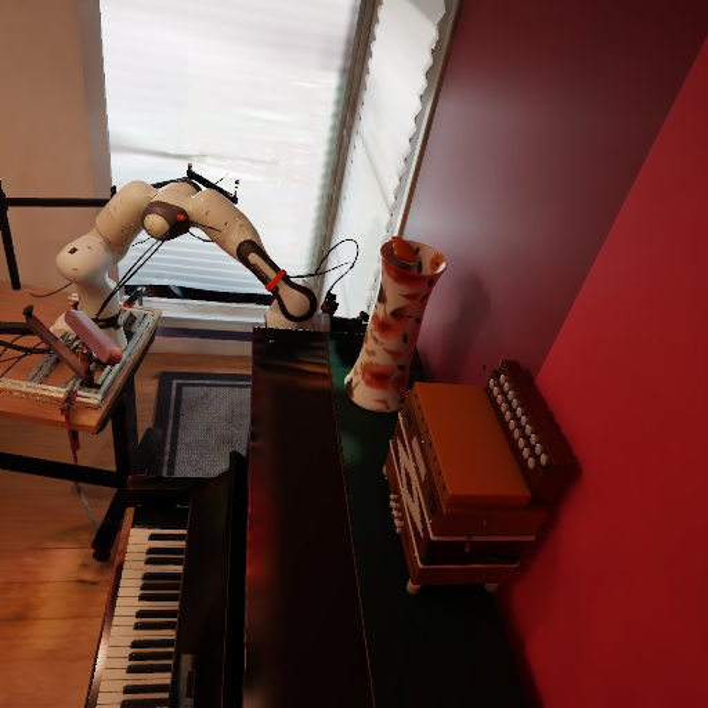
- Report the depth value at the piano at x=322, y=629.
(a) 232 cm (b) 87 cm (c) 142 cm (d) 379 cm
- b
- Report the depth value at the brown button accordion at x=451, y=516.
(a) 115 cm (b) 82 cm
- b
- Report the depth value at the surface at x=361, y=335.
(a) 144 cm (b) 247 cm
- a
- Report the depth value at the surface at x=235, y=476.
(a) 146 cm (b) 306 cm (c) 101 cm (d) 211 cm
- a
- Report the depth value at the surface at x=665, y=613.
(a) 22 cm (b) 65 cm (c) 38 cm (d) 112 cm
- b
